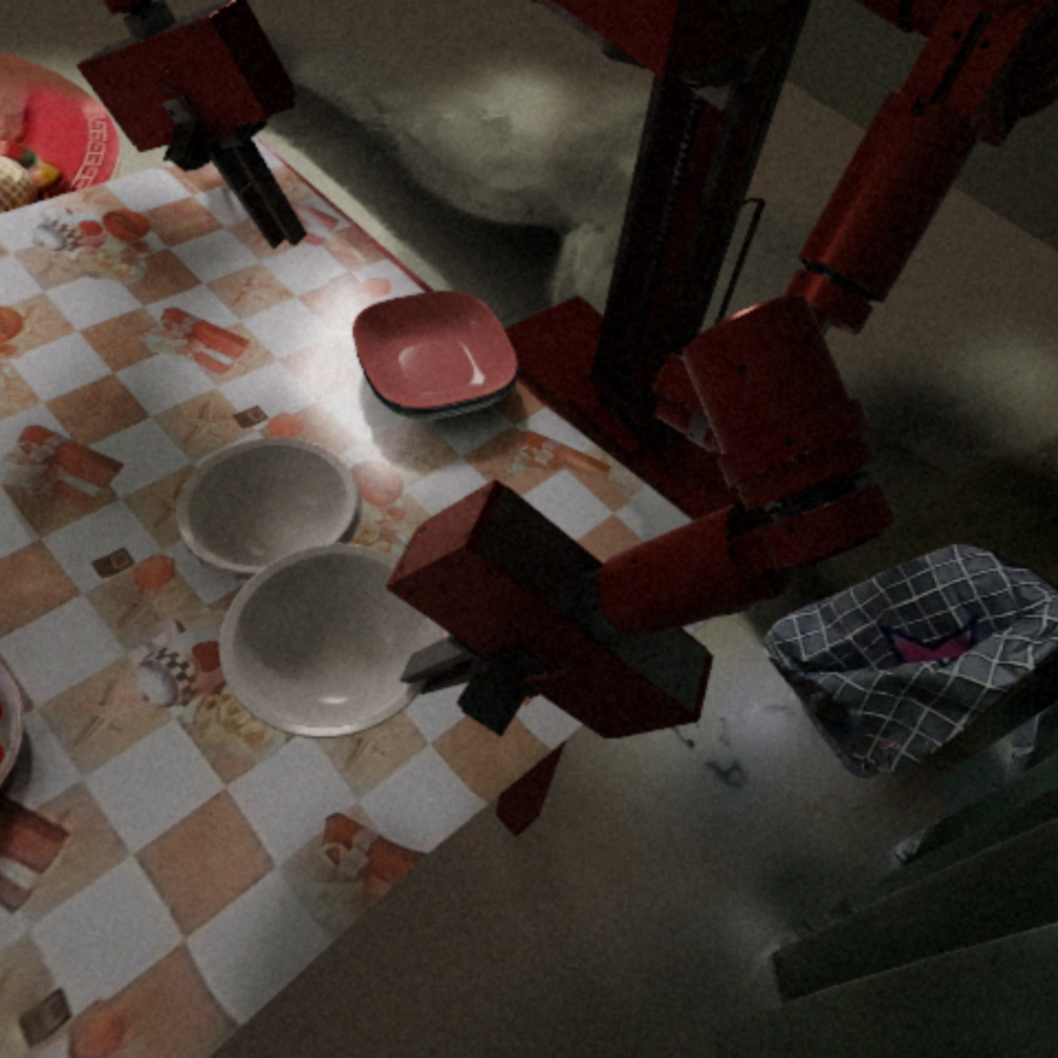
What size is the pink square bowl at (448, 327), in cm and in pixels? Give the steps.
Physical size ~ 14.5 cm
Edges: (363, 366), (504, 331)
Size in pixels = sqrt((504 - 363)**2 + (366 - 331)**2) = 145 px
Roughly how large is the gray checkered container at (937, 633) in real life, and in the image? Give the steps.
Physical size ~ 37.7 cm
Edges: (811, 718), (1031, 568)
Size in pixels = sqrt((1031 - 811)**2 + (718 - 568)**2) = 266 px
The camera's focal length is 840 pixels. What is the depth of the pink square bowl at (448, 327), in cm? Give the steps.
Depth = focal length * physical size / size in pixels = 840 * 14.5 / 145 = 84.0 cm
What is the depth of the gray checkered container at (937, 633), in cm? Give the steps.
Depth = focal length * physical size / size in pixels = 840 * 37.7 / 266 = 119.1 cm
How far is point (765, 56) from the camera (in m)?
0.932
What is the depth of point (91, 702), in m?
0.607
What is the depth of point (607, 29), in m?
0.736
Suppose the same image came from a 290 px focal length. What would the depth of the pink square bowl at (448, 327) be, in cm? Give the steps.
Depth = focal length * physical size / size in pixels = 290 * 14.5 / 145 = 29.0 cm
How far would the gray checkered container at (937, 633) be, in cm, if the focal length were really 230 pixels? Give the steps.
Depth = focal length * physical size / size in pixels = 230 * 37.7 / 266 = 32.6 cm
